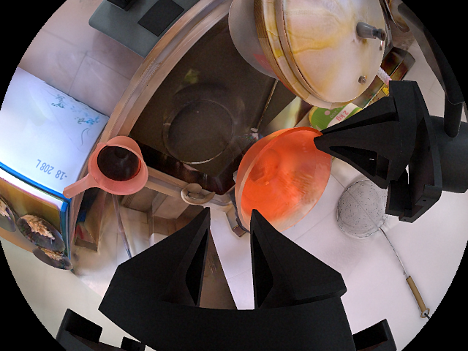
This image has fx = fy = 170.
how should u move the fingers to reach pixel 282,27 (side, height, depth)
Right: 5.9 centimetres; up: 16.7 centimetres; forward: 11.5 centimetres
Where do I need to move, side to side and up and down, to be pointing at pixel 366,161?
Right: 11.9 centimetres; up: 3.5 centimetres
What's the fingertip-to-target distance if the target is the pink plastic water ladle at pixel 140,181?
36.0 centimetres
On which side, left or right, of the fingers is pixel 257,190?
Right
